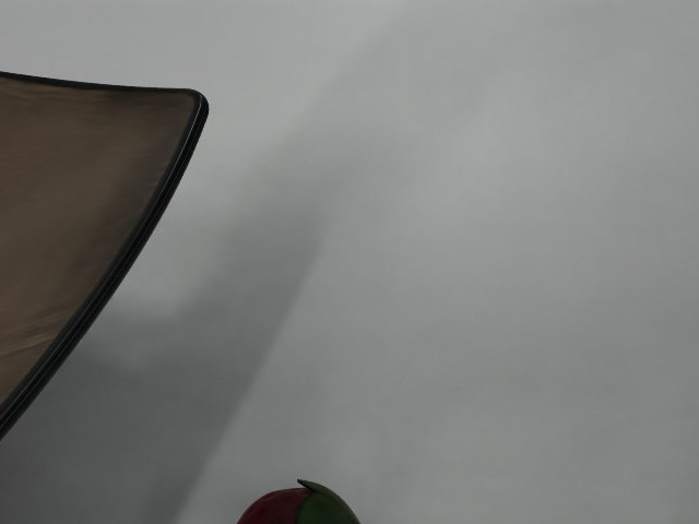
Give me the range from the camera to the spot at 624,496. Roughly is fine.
38 centimeters

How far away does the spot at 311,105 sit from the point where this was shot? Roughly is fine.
54 centimeters

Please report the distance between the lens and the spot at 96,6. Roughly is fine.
60 centimeters

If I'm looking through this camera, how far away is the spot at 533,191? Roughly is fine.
50 centimeters

